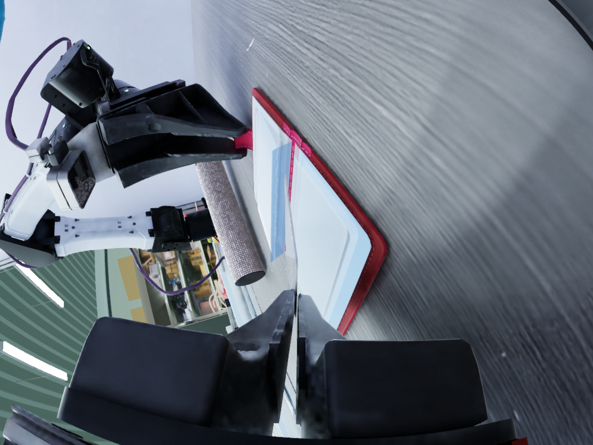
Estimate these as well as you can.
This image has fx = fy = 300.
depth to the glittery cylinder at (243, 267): 32.1 cm
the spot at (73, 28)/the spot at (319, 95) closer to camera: the spot at (319, 95)
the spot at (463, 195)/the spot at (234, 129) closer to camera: the spot at (463, 195)
